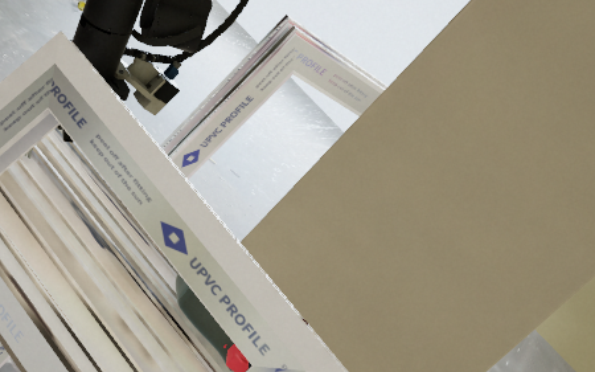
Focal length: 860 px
**Question:** is pixel [103, 105] further away than 30 cm from cam
**Answer:** Yes

**Question:** depth from camera for pixel [15, 299]
In cm, please. Number only.
**Answer:** 80.4

**Question:** Depth of pixel [4, 330] from the viewer, in cm? Number only.
**Answer:** 80.9

